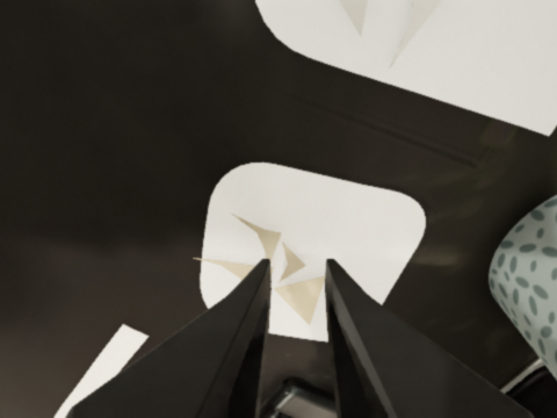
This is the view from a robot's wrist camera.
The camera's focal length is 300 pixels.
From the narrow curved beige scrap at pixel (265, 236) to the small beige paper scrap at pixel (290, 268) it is 2 cm.
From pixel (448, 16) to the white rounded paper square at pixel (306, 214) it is 8 cm.
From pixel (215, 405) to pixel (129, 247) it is 10 cm.
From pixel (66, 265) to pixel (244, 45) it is 12 cm.
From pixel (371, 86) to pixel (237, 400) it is 10 cm.
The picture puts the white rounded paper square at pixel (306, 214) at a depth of 12 cm.
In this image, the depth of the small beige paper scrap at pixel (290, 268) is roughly 13 cm.
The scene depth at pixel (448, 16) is 8 cm.
